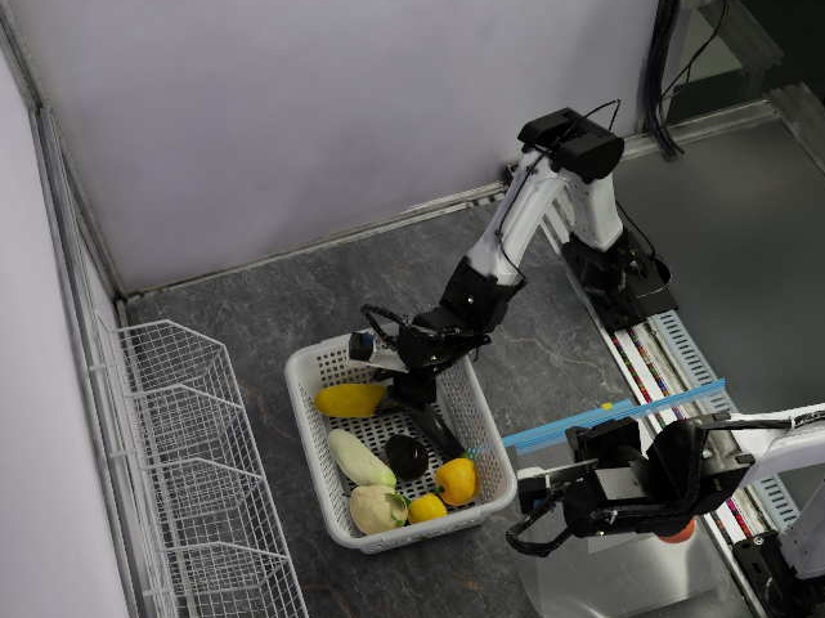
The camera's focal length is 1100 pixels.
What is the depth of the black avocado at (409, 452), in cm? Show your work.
True size ≈ 5.9 cm
Edge pixels: (392, 471), (420, 442)
Size in the image = √((420 − 392)² + (471 − 442)²) = 40 px
Depth = focal length × true size ÷ size in the image = 1100 × 5.9 ÷ 40 = 162.2 cm
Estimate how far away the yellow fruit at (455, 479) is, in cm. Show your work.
True size ≈ 6.5 cm
Edge pixels: (446, 462), (467, 503)
Size in the image = √((467 − 446)² + (503 − 462)²) = 46 px
Depth = focal length × true size ÷ size in the image = 1100 × 6.5 ÷ 46 = 155.4 cm
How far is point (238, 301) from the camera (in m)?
1.87
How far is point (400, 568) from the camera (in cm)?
156.3
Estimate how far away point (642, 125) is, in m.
2.03
